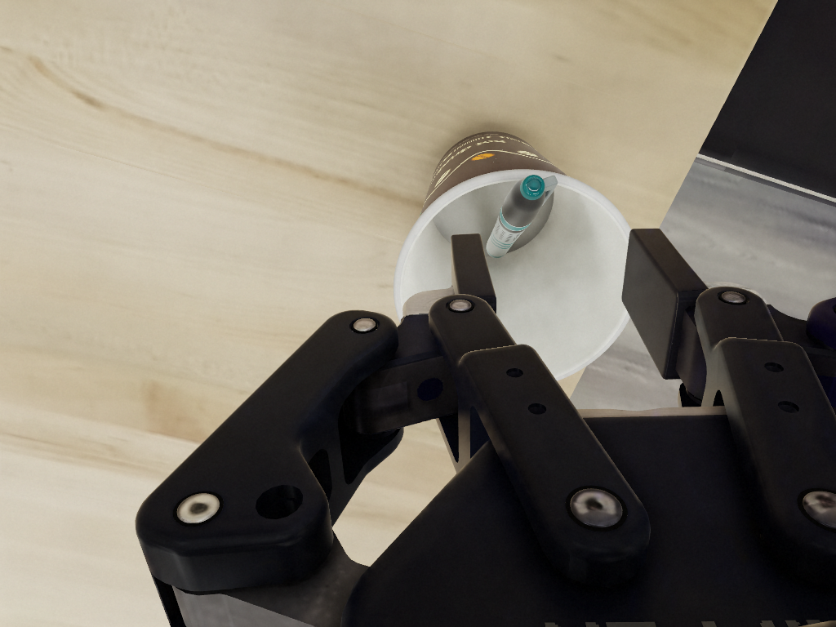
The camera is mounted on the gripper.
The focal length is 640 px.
Question: Straight-line distance, gripper fingertips to the marker pen? (in cm)
Answer: 10.8

Question: Say whether the arm needs to shift left or right to align with the point at (298, 101).
Answer: left

Question: Are my finger tips less than 2.7 cm off from the point at (600, 203)? Answer yes or no.
Answer: No

Question: Compute the displacement from the fingertips to the point at (194, 318) in the end-effector frame. (in cm)
Answer: left 16.4, down 11.0 and forward 16.1

Question: Teleop check — nudging the hand 30 cm forward, would it still be short of the point at (298, 101)? Answer yes or no.
Answer: No

